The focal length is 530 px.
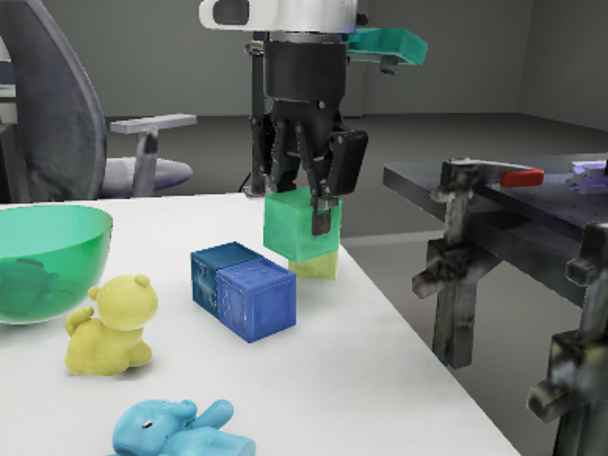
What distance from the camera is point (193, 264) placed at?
534 millimetres

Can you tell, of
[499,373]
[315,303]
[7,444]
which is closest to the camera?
[7,444]

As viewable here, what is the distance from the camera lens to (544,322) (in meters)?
1.751

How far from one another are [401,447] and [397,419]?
0.028m

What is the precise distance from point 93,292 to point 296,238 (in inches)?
6.92

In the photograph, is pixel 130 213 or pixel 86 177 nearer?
pixel 130 213

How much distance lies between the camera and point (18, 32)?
4.973ft

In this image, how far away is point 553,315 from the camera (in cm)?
179.2

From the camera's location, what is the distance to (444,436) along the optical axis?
0.365m

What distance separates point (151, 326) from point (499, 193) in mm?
360

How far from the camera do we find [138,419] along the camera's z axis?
0.328 meters

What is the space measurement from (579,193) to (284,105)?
30.3cm

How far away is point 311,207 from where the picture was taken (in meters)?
0.484

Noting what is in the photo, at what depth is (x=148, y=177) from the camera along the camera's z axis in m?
1.529

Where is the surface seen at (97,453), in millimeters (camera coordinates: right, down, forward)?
(-134, 147, 350)

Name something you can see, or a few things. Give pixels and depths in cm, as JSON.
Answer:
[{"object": "blue block", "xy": [264, 312], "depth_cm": 47.5}, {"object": "green block", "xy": [284, 231], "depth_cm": 49.8}, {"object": "chair", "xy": [71, 168], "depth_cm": 159.4}, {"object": "yellow rubber toy animal", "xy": [107, 350], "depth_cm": 42.2}]

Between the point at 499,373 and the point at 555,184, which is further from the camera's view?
the point at 499,373

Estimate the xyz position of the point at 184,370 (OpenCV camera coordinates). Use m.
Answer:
(-0.098, 0.117, 0.437)
